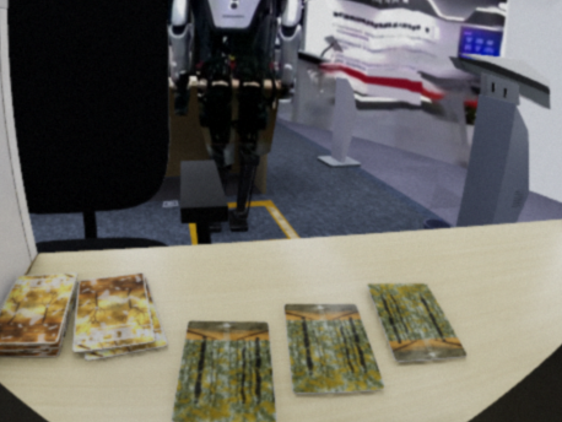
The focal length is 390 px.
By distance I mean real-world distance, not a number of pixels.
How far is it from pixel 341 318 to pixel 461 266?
0.155 m

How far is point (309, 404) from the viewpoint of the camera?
190 mm

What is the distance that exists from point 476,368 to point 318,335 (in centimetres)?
10.9

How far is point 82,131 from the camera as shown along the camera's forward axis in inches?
31.05

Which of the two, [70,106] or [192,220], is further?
[70,106]

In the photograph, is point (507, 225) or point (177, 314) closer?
point (177, 314)

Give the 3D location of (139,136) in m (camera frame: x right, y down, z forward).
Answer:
(-0.318, -0.171, 0.825)

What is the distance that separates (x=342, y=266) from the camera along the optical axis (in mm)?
330

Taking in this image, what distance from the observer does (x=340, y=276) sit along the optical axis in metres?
0.315

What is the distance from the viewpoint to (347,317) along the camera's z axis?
261mm

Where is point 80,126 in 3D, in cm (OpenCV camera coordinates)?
(-45.1, -19.6, 78.4)

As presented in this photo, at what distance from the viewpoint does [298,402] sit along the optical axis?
191 mm

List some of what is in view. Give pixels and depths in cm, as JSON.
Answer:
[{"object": "stacked yellow cards", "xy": [102, 325], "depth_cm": 22.7}, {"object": "forest picture card", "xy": [419, 317], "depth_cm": 26.1}]

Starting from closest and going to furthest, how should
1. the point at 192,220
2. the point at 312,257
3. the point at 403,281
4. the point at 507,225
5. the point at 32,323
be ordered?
the point at 32,323 < the point at 403,281 < the point at 312,257 < the point at 507,225 < the point at 192,220

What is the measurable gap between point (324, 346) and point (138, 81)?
760 millimetres

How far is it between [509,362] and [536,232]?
285 mm

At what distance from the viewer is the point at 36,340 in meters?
0.197

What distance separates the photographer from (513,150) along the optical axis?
1306 millimetres
